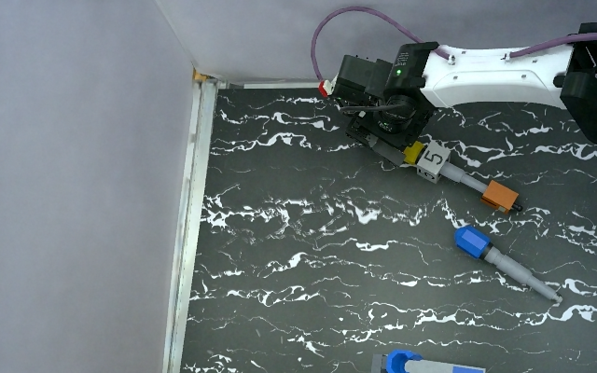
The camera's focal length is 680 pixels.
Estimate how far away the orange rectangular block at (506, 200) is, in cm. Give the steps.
Actual span ≈ 6.3 cm
Edges: (486, 190), (522, 209)
Apparent span = √((522 - 486)² + (209 - 190)²) = 41 px
Distance = focal length · actual span / apparent span = 680 · 6.3 / 41 = 104.5 cm
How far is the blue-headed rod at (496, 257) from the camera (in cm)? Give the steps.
Actual span ≈ 18.5 cm
Edges: (456, 230), (561, 301)
Apparent span = √((561 - 456)² + (301 - 230)²) = 127 px
Distance = focal length · actual span / apparent span = 680 · 18.5 / 127 = 99.1 cm
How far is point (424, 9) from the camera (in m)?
0.976
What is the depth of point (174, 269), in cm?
118.7
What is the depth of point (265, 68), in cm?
123.4
